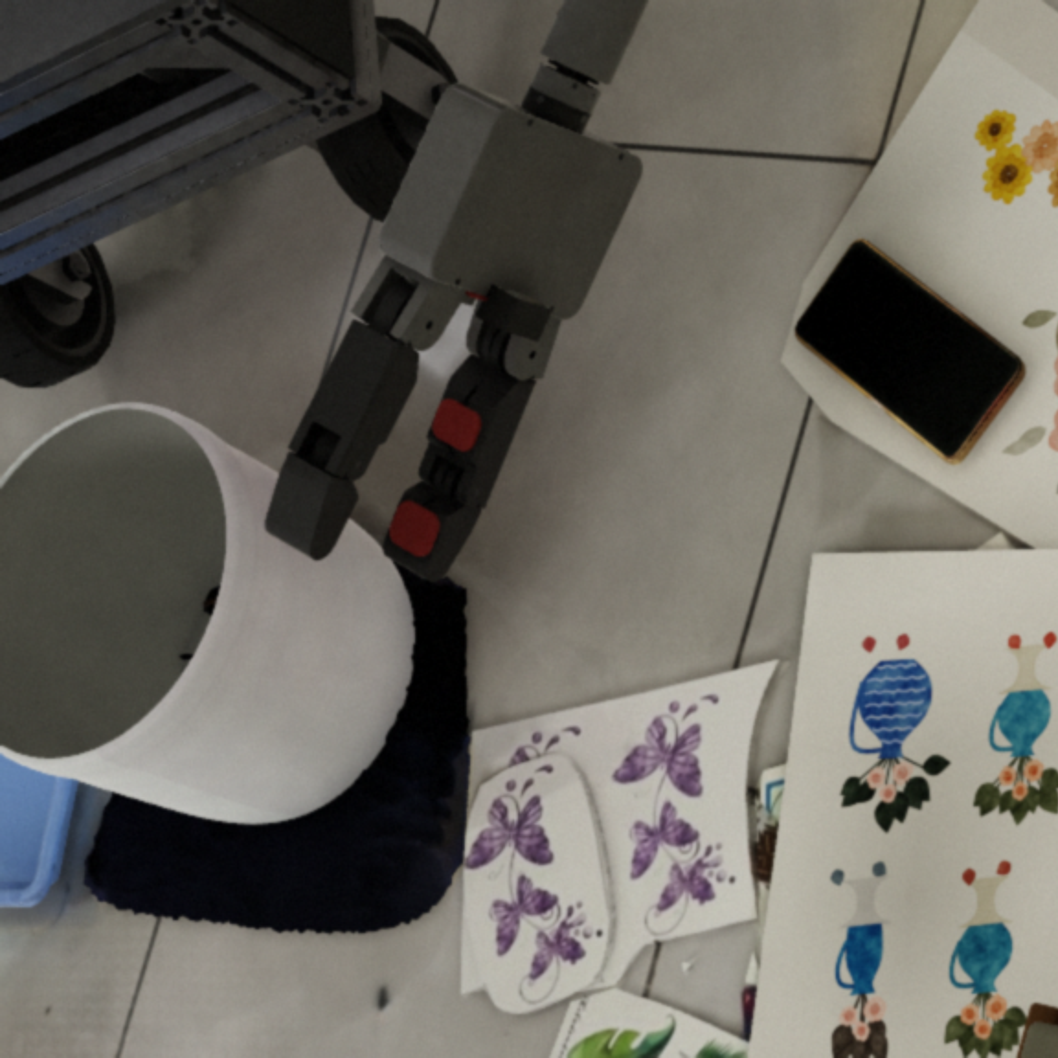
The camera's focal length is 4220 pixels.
estimated width of the black phone: 0.08 m.
